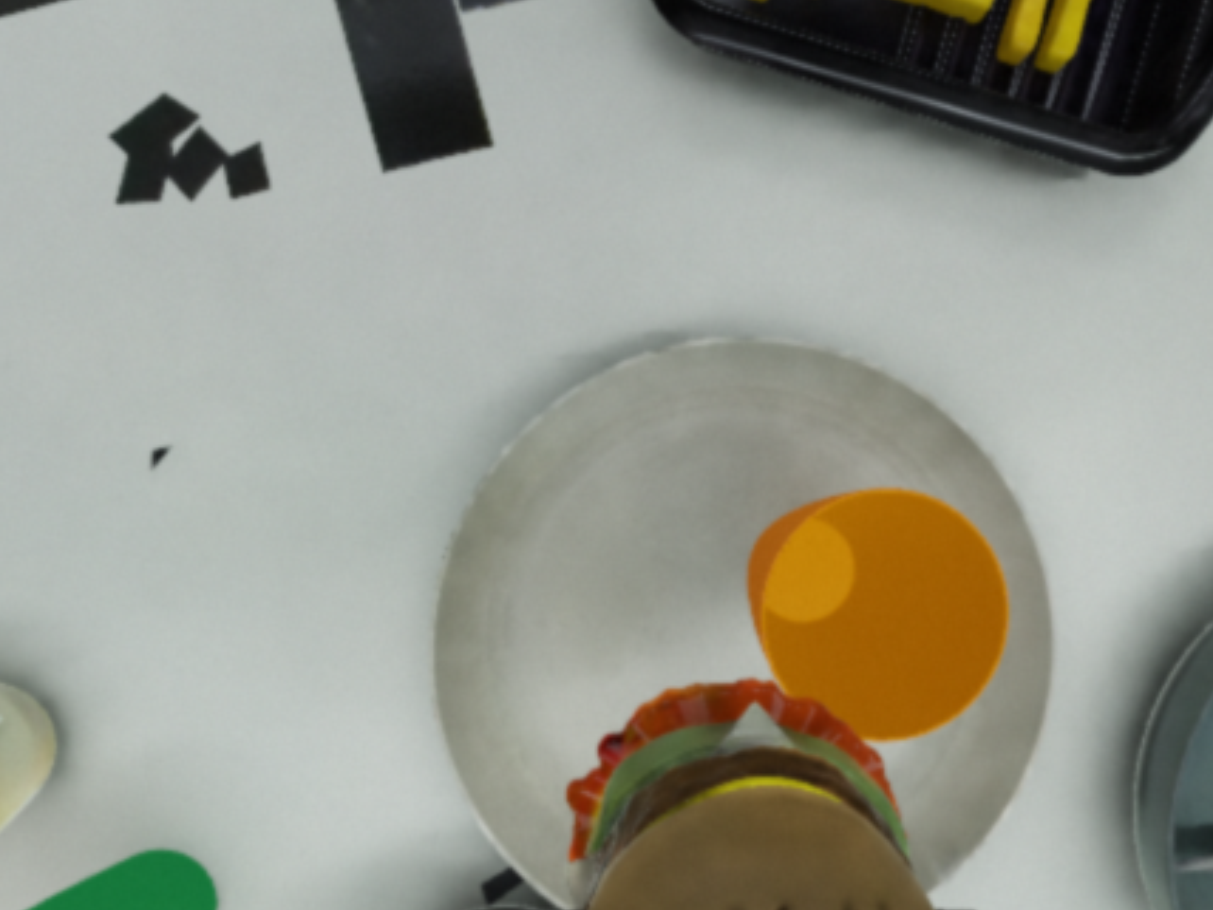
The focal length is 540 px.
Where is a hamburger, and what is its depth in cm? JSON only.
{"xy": [783, 837], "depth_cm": 8.6}
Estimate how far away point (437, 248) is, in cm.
24.1
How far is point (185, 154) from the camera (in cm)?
23.6
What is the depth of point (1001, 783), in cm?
22.4
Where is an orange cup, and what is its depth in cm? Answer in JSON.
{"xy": [874, 636], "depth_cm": 21.8}
